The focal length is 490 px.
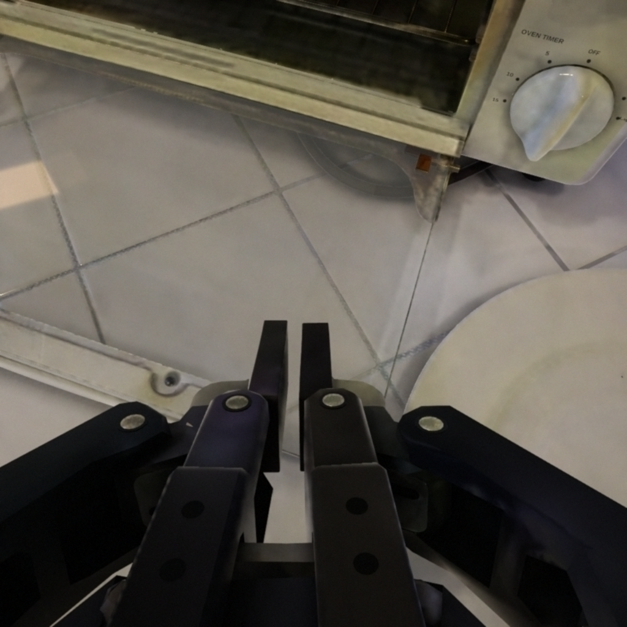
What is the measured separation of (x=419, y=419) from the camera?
0.09 m

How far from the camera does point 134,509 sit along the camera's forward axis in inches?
3.67

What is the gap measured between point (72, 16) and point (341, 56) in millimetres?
148

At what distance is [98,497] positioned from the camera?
95 mm

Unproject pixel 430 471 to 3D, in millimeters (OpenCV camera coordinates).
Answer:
(21, 29, 90)

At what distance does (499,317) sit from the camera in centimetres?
21.5

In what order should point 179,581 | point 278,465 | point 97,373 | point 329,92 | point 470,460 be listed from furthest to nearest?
point 329,92
point 97,373
point 278,465
point 470,460
point 179,581

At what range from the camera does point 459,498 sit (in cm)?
10.0

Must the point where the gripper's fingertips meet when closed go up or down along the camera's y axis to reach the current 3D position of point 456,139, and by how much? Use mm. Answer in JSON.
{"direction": "up", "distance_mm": 98}

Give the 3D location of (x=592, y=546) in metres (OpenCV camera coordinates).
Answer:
(0.038, 0.032, 0.067)

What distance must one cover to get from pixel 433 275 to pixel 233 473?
0.20 metres

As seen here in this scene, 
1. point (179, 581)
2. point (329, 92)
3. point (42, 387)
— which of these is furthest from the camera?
point (329, 92)

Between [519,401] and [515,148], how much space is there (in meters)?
0.12

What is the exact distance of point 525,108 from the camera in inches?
8.25

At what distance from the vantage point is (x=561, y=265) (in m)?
0.25

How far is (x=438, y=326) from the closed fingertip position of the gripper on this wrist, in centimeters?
11.6

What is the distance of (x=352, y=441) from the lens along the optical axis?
0.283 ft

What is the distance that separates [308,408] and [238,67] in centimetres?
22.1

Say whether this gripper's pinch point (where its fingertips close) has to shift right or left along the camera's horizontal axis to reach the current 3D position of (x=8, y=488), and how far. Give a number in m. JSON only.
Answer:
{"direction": "left", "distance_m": 0.041}

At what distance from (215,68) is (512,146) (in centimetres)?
15.6

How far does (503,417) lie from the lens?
0.673 feet

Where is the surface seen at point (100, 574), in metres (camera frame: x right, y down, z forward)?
(-0.039, 0.048, 0.091)

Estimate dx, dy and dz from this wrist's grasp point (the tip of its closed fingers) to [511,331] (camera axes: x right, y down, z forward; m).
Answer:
(0.092, -0.004, 0.071)

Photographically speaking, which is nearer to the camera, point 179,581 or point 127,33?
point 179,581

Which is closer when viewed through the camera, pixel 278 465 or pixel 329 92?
pixel 278 465

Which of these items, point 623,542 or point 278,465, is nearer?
point 623,542

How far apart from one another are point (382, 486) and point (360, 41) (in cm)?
25.8
